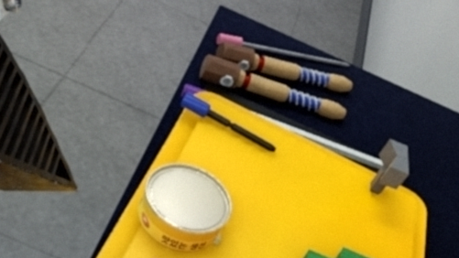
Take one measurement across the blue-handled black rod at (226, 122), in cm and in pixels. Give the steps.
Physical size ≈ 10.6 cm
Endpoints: (183, 98), (275, 150)
Size in pixels = √((275 - 183)² + (150 - 98)²) = 106 px
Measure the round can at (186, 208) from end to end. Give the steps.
Physical size ≈ 7.2 cm
Endpoints: (143, 194), (226, 222)
Size in pixels = √((226 - 143)² + (222 - 194)²) = 88 px
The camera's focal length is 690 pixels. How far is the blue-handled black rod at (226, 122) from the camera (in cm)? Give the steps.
Depth = focal length × physical size / size in pixels = 690 × 10.6 / 106 = 69.0 cm
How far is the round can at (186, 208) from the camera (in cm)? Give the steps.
Depth = focal length × physical size / size in pixels = 690 × 7.2 / 88 = 56.5 cm
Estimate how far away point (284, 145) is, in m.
0.719
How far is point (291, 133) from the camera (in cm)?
74.9
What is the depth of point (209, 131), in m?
0.691
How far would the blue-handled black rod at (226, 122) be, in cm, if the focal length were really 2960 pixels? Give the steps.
Depth = focal length × physical size / size in pixels = 2960 × 10.6 / 106 = 296.0 cm
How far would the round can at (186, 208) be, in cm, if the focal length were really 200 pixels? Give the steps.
Depth = focal length × physical size / size in pixels = 200 × 7.2 / 88 = 16.4 cm
